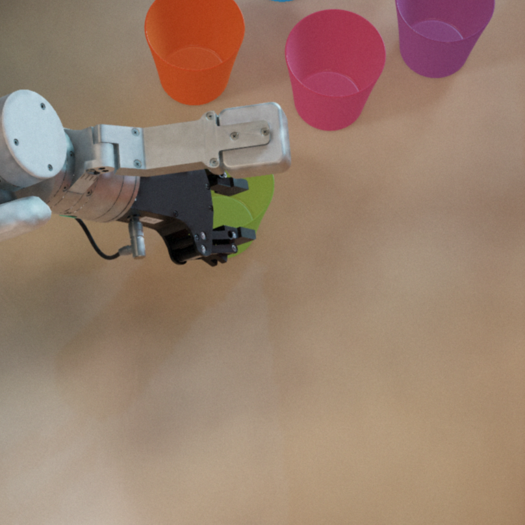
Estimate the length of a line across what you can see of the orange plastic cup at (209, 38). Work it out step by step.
Physical size ~ 7.8 cm
Endpoints: (153, 57), (244, 27)
Size in pixels = sqrt((244 - 153)**2 + (57 - 27)**2) = 96 px
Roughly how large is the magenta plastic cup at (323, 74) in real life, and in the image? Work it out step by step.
Physical size ~ 9.6 cm
Endpoints: (302, 118), (355, 13)
Size in pixels = sqrt((355 - 302)**2 + (118 - 13)**2) = 118 px
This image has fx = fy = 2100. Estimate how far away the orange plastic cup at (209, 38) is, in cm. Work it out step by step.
Depth = focal length * physical size / size in pixels = 2100 * 7.8 / 96 = 170.6 cm
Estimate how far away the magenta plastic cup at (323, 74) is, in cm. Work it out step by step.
Depth = focal length * physical size / size in pixels = 2100 * 9.6 / 118 = 170.8 cm
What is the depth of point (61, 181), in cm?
135.1
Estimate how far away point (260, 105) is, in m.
1.356
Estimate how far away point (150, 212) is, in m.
1.435
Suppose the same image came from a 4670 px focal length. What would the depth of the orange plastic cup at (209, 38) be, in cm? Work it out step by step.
Depth = focal length * physical size / size in pixels = 4670 * 7.8 / 96 = 379.4 cm
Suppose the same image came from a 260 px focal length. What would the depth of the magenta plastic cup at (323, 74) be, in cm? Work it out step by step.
Depth = focal length * physical size / size in pixels = 260 * 9.6 / 118 = 21.2 cm
